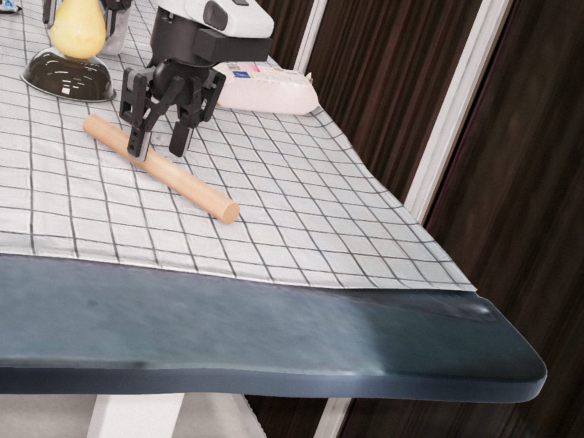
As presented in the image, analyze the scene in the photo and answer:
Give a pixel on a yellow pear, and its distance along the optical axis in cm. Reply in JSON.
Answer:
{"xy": [86, 40], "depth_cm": 112.2}

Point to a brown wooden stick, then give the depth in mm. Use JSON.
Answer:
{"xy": [91, 122], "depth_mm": 1021}

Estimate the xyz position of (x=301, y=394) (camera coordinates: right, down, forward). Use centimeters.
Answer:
(0.8, 14.9, 72.5)

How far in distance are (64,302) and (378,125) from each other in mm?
781

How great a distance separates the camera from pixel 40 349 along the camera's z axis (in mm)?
639

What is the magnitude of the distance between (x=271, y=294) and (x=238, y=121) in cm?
49.5

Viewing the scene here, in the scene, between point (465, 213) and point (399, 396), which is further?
point (465, 213)

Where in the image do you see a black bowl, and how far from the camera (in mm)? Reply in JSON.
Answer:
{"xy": [96, 85], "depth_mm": 1146}

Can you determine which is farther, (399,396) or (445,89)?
(445,89)

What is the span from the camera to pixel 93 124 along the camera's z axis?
1.02 m

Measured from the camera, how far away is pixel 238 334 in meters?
0.74

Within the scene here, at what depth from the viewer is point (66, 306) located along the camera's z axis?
0.70 meters

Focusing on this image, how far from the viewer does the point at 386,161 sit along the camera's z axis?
135.0cm

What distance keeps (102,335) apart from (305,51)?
105.4 centimetres

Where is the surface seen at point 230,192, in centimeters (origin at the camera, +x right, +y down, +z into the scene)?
(-7.4, -3.2, 101.5)

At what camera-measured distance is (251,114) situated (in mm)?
1312

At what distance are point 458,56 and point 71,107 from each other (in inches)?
21.17

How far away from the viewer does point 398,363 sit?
2.550 feet

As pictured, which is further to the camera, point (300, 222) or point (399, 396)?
point (300, 222)

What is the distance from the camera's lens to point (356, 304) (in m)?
0.85
